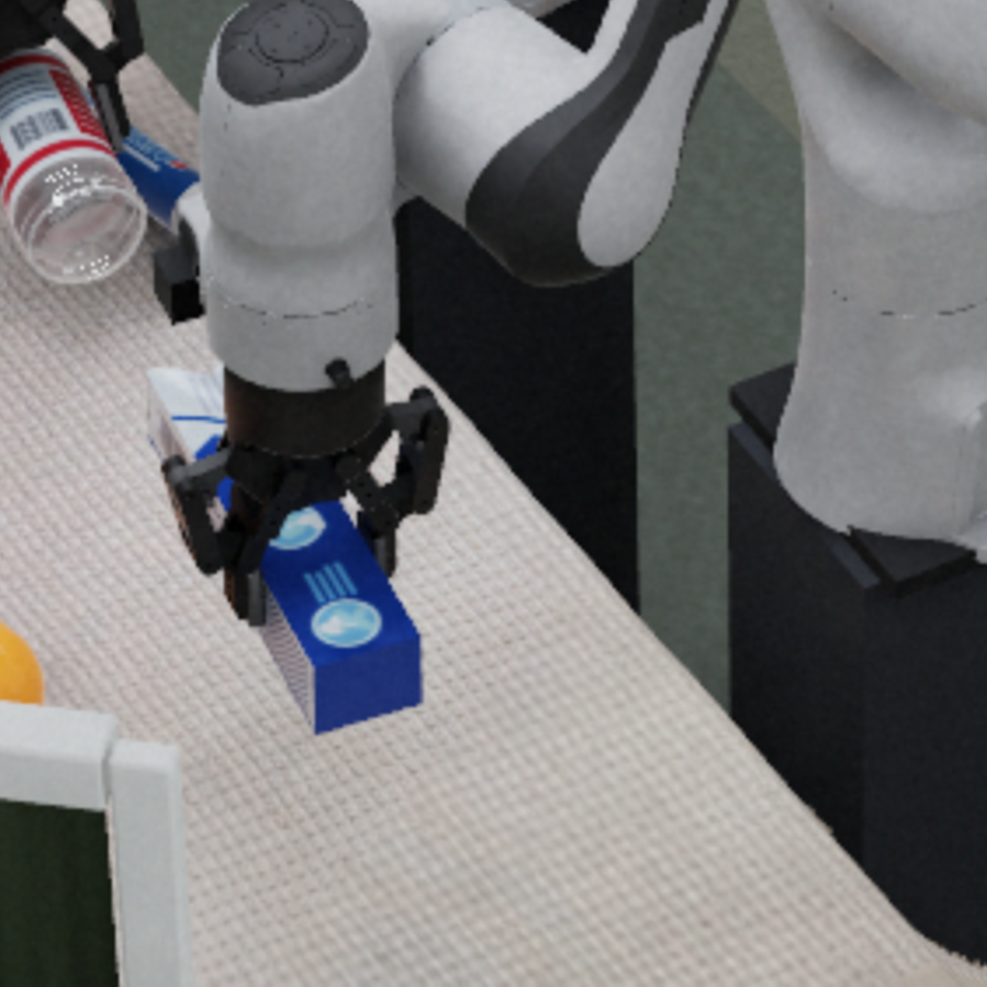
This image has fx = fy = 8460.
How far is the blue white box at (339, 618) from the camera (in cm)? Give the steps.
True size ≈ 6.8 cm
Opposite edges: (273, 656), (393, 588)
Size in the image = √((393 - 273)² + (656 - 588)²) = 138 px
Distance from the camera = focal length × true size / size in the image = 8460 × 6.8 / 138 = 416.9 cm
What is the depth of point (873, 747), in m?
4.319
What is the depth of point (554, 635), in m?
4.223
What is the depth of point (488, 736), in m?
4.168
